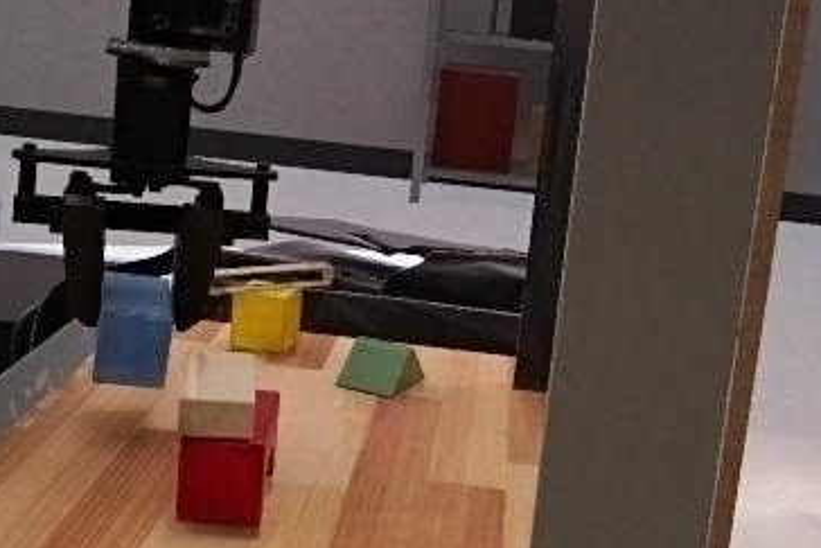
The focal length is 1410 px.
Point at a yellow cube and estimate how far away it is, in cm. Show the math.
Pixel: (274, 310)
Edges: (230, 321), (299, 321)
Span in pixels = 299 − 230 = 69 px
Physical span ≈ 3.6 cm
Depth = focal length × physical span ÷ span in pixels = 1410 × 3.6 ÷ 69 = 73.6 cm
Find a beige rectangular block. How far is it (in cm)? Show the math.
Pixel: (219, 404)
Edges: (180, 392), (254, 396)
Span in pixels = √((254 − 180)² + (396 − 392)²) = 74 px
Physical span ≈ 2.5 cm
Depth = focal length × physical span ÷ span in pixels = 1410 × 2.5 ÷ 74 = 47.6 cm
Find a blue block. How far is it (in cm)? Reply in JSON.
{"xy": [129, 328], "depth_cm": 53.2}
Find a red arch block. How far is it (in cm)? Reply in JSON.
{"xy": [222, 467], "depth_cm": 47.4}
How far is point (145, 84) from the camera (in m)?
0.531
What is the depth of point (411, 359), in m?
0.655
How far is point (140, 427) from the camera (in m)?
0.573
